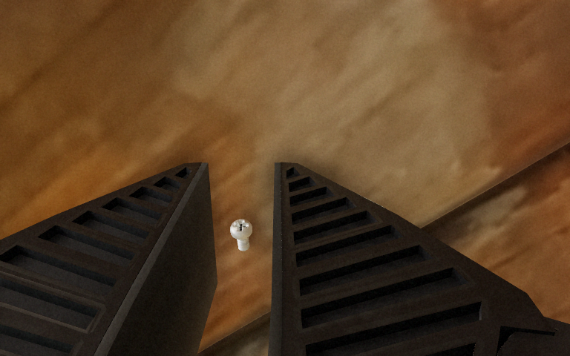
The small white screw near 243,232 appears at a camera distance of 87 mm.
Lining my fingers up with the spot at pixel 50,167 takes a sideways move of 45 mm left.
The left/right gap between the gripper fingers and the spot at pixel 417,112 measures 36 mm right.
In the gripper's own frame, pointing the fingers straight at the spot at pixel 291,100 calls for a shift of 9 mm right and 22 mm up.
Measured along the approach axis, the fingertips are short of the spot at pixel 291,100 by 16 mm.
